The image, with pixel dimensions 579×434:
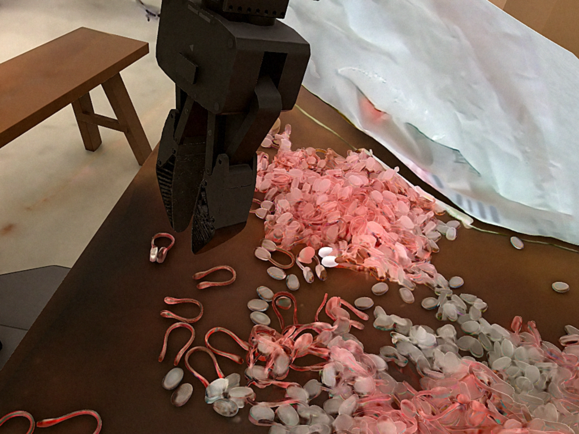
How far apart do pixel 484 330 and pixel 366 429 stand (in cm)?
16.0

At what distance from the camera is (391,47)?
54.7 cm

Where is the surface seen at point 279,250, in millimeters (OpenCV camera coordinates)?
(-10, 33, 440)

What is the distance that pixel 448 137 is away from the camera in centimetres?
54.6

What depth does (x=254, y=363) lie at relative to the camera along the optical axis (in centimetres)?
34.0

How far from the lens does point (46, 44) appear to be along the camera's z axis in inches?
51.91

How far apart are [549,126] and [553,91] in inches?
4.04

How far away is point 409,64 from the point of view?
0.551m

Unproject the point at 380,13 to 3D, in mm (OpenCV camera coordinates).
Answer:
(113, -252, 559)

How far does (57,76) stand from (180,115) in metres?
1.069

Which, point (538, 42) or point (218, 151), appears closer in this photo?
point (218, 151)

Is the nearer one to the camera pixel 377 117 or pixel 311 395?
pixel 311 395

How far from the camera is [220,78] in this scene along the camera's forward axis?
24.1 cm

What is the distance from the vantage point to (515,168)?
1.813ft

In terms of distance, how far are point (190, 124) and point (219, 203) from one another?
0.060 meters

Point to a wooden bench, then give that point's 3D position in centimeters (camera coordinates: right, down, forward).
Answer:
(29,87), at (-64.6, -32.0, 112.0)

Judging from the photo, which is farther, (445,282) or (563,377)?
(445,282)

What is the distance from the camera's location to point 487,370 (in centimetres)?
35.0
